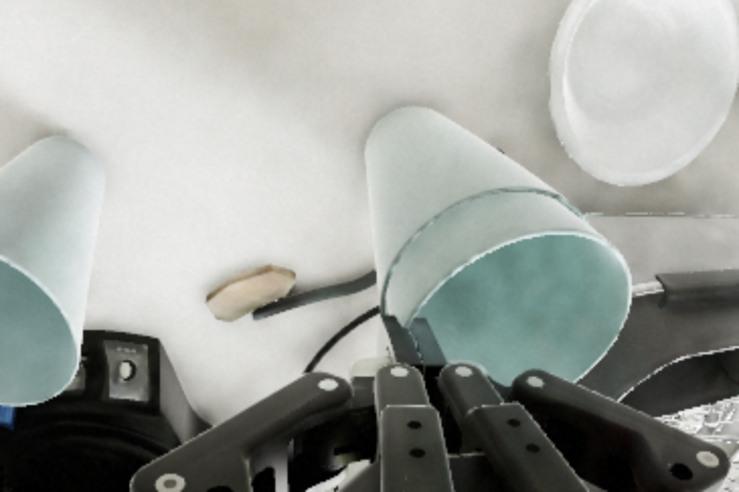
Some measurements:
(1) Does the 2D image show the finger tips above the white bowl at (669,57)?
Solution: No.
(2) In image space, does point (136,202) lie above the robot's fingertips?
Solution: Yes.
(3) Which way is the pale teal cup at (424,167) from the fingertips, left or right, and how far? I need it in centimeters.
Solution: 1.5 cm right, roughly.
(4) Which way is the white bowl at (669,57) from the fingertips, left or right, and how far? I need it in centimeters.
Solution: 19.0 cm right, roughly.
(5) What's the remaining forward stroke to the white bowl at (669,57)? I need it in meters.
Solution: 0.128 m along the approach axis.
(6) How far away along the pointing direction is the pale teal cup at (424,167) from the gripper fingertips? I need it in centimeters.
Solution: Roughly 4.5 cm ahead of the tips.
